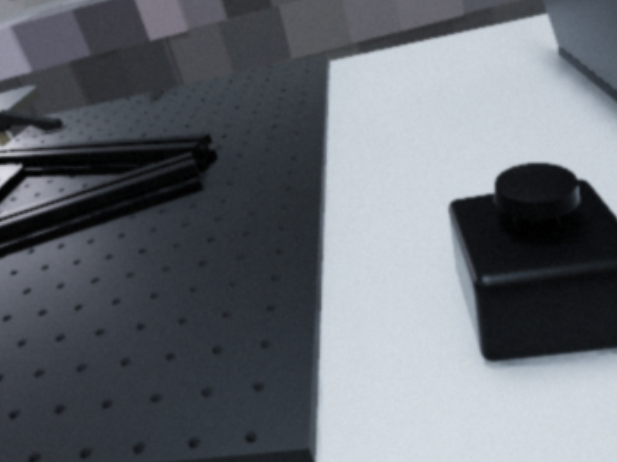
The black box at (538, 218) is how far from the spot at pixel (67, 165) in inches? 21.1
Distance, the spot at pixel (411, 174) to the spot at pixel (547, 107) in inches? 6.4
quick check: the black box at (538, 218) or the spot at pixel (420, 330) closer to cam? black box at (538, 218)
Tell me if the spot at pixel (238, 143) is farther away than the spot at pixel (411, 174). yep
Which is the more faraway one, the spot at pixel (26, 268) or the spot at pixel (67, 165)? spot at pixel (67, 165)
